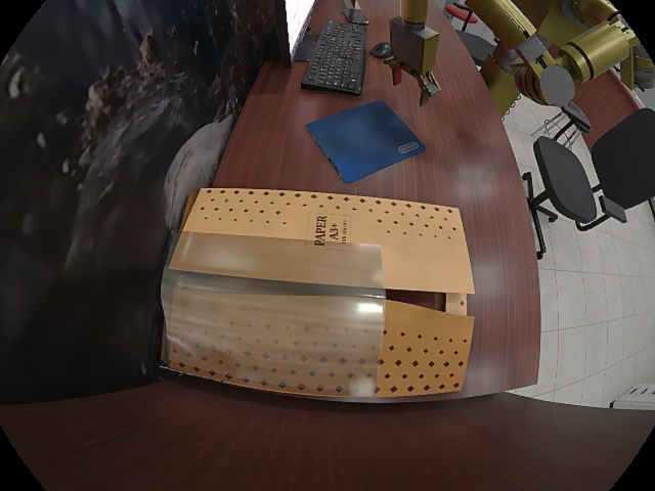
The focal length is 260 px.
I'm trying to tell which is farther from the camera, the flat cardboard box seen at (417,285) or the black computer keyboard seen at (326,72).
the black computer keyboard

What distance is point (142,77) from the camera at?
223 millimeters

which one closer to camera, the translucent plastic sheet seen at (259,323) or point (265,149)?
the translucent plastic sheet seen at (259,323)

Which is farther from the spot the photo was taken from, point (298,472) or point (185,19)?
point (185,19)

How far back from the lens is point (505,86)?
653 millimeters

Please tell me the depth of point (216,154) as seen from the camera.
512 millimeters

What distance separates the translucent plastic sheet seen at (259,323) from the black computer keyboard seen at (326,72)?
607 millimeters

